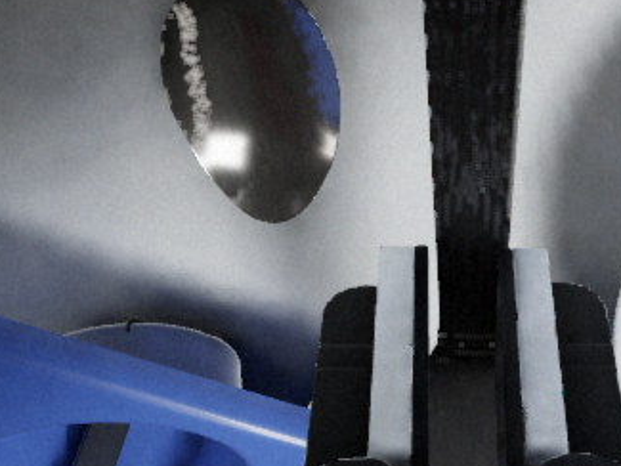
Between the ribbed spoon at column 262, row 132 and the surface at column 507, row 29, which is nearer the lens?
A. the ribbed spoon at column 262, row 132
B. the surface at column 507, row 29
Answer: B
what's the real distance the ribbed spoon at column 262, row 132 to the surface at column 448, row 461
A. 0.107 m
B. 0.058 m
Answer: A
Tell me which of the surface at column 128, row 463 and the surface at column 302, row 86 sits nearer to the lens.
A. the surface at column 128, row 463
B. the surface at column 302, row 86
Answer: B
What depth does the camera see the surface at column 448, row 461 at?
A. 0.230 m
B. 0.103 m
C. 0.154 m
Answer: C
nearer the camera? the surface at column 505, row 396 or the surface at column 237, row 459
A. the surface at column 237, row 459
B. the surface at column 505, row 396
Answer: B
Looking at this photo, what's the depth of the surface at column 388, row 98?
A. 0.127 m
B. 0.230 m
C. 0.071 m
Answer: B
What is the Euclidean distance between the surface at column 507, row 29 and the surface at column 388, row 98?
A. 0.035 m
B. 0.232 m
C. 0.123 m
D. 0.066 m
Answer: C
